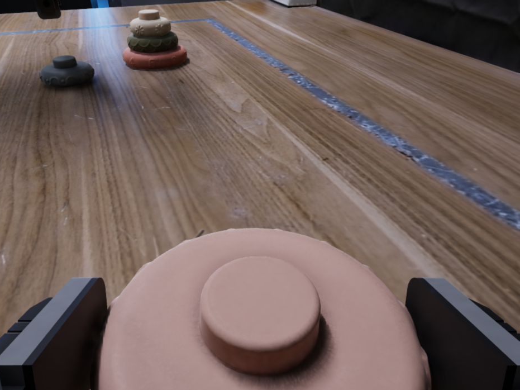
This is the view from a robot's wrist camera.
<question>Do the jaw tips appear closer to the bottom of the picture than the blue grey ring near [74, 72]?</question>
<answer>Yes.</answer>
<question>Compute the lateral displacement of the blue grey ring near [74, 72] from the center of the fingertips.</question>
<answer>I'd say 0.189m left.</answer>
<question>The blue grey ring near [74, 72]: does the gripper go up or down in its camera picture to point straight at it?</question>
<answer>Should be up.</answer>
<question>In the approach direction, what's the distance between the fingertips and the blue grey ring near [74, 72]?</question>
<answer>That'd be 0.387m.</answer>
